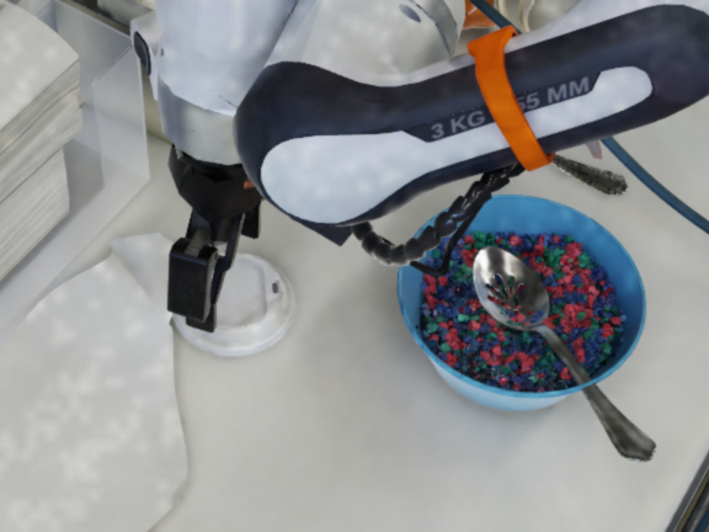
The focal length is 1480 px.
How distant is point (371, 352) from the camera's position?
108.8cm

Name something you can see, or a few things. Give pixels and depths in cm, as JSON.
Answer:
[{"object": "blue bowl", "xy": [410, 297], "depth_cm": 106.2}]

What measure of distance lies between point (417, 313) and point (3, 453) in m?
0.308

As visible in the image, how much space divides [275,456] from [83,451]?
0.436 ft

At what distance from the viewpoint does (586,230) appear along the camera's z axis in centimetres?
109.4

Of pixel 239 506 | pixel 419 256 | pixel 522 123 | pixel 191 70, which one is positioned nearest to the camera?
pixel 522 123

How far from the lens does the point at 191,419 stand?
1.045 m

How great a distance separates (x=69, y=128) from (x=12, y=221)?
0.275ft

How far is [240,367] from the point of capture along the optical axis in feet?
3.521

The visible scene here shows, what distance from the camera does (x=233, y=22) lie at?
0.821 meters

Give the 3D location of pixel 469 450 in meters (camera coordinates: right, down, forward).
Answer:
(0.081, 0.129, 1.043)

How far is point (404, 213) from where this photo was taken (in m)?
1.169

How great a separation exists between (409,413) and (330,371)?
66 mm

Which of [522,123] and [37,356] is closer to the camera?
[522,123]

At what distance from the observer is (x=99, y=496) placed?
1.000 metres

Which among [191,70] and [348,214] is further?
[191,70]

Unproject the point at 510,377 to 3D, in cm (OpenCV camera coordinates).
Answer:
(10.8, 7.7, 102.9)

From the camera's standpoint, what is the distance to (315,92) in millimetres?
748
